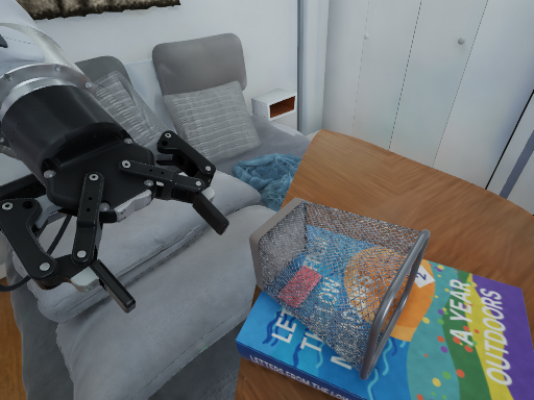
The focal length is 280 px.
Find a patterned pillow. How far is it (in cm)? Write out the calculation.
Pixel: (214, 109)
Edge pixels: (200, 90), (225, 159)
Size in pixels = √((225 − 200)² + (159 − 90)²) = 73 px
True size ≈ 41.4 cm
Distance from the camera = focal length × true size ÷ size in pixels = 280 × 41.4 ÷ 73 = 158.8 cm
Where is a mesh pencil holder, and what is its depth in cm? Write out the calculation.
Pixel: (267, 230)
Edge pixels: (251, 233), (403, 309)
Size in pixels = √((403 − 251)² + (309 − 233)²) = 170 px
True size ≈ 16.3 cm
Distance from the camera = focal length × true size ÷ size in pixels = 280 × 16.3 ÷ 170 = 26.8 cm
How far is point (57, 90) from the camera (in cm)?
20.7
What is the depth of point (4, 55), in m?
0.18
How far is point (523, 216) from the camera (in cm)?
42.0
